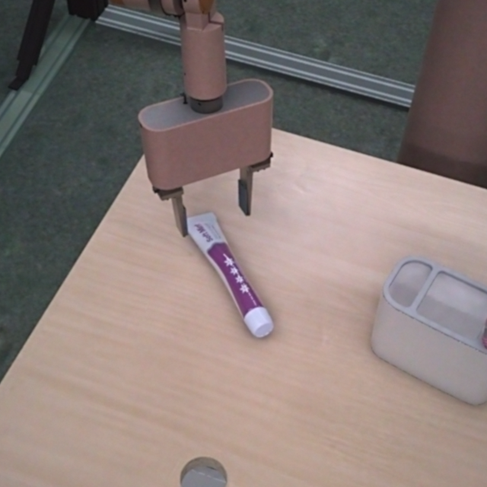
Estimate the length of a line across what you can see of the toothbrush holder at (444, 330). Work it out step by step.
Actual size ≈ 13.2 cm
Endpoints: (420, 380), (471, 278)
Size in the image = √((471 - 420)² + (380 - 278)²) = 114 px
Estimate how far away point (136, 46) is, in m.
2.21
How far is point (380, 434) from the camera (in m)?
0.91
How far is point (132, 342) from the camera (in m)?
0.97
